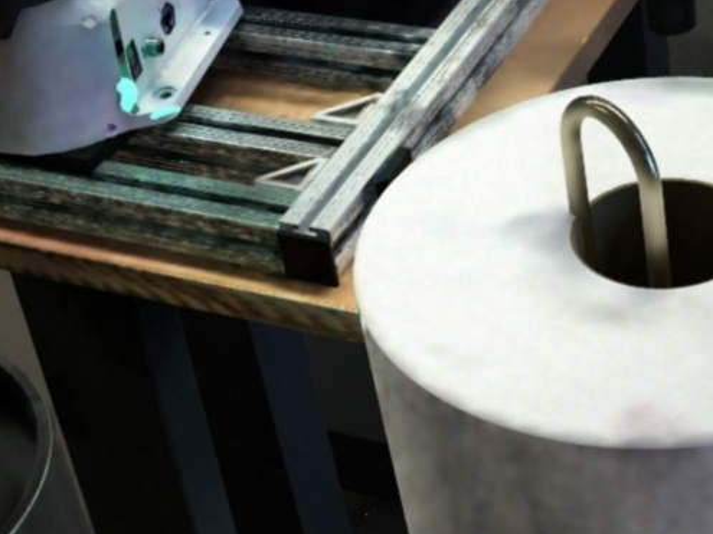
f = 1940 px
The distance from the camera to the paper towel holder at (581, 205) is 47.0 centimeters.
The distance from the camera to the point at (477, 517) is 44.4 centimeters.
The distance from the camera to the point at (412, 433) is 44.9 centimeters.
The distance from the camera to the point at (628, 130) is 43.4 centimeters.
